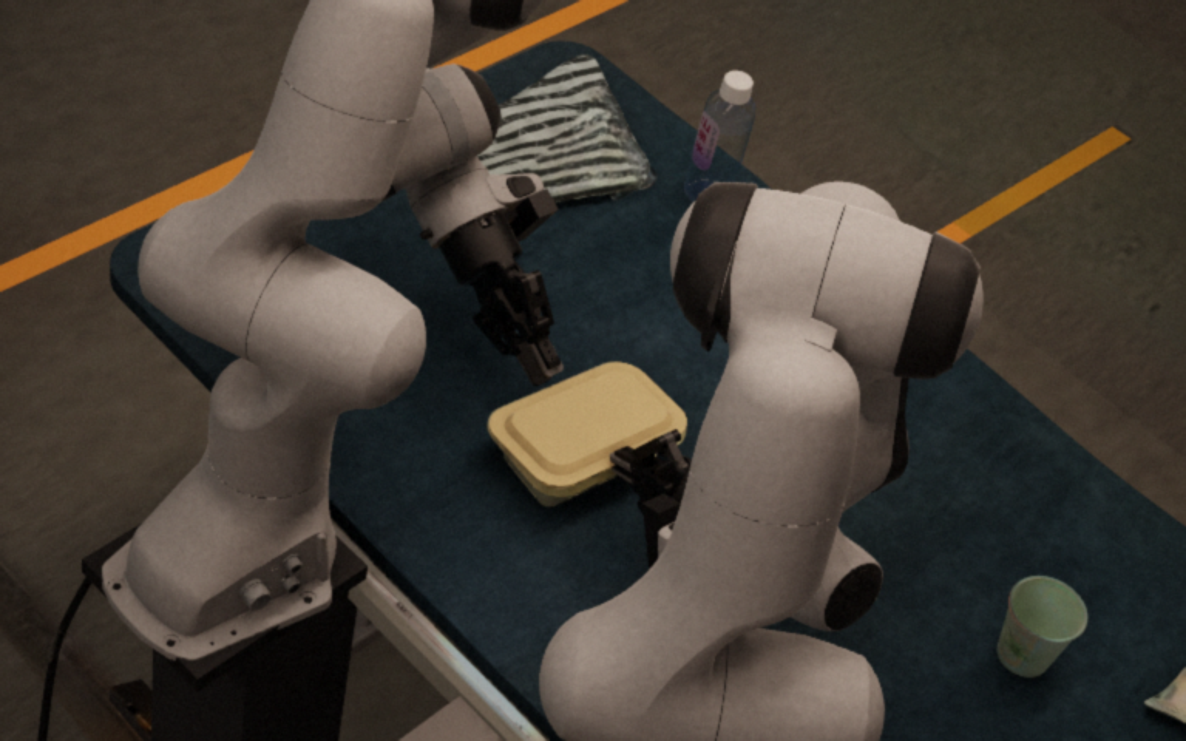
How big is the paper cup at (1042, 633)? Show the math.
Physical size: about 9.9 cm
Opposite edges: (1032, 677), (1055, 579)
Apparent size = sqrt((1055 - 1032)^2 + (677 - 579)^2) = 101 px
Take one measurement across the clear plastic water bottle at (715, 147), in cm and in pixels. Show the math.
Physical size: about 5.8 cm
Opposite edges: (695, 142), (744, 156)
Apparent size = sqrt((744 - 695)^2 + (156 - 142)^2) = 51 px
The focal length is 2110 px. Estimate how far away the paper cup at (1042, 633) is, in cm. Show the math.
Distance from the camera = focal length * physical size / apparent size = 2110 * 9.9 / 101 = 206.8 cm
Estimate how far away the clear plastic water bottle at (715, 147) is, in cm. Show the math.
Distance from the camera = focal length * physical size / apparent size = 2110 * 5.8 / 51 = 240.0 cm
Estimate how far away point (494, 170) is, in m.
2.40
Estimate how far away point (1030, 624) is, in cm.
208.8
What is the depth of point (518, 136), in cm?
244.7
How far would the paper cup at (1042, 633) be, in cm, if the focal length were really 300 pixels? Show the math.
Distance from the camera = focal length * physical size / apparent size = 300 * 9.9 / 101 = 29.4 cm
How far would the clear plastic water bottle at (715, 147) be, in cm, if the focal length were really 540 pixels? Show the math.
Distance from the camera = focal length * physical size / apparent size = 540 * 5.8 / 51 = 61.4 cm
